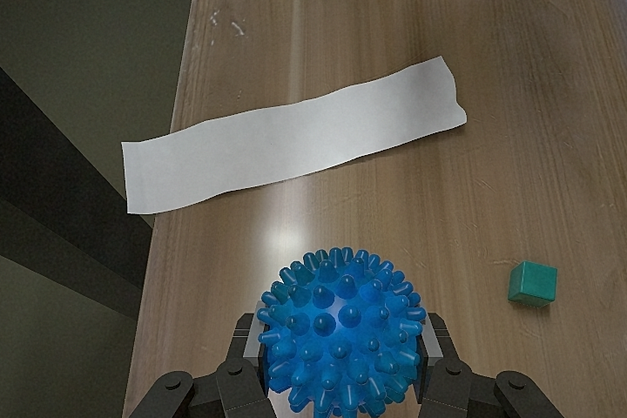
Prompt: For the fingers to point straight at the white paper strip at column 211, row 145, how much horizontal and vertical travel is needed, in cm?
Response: 11.0 cm to the left, 1.5 cm up.

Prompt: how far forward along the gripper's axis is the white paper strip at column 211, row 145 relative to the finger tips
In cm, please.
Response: 24.4 cm.

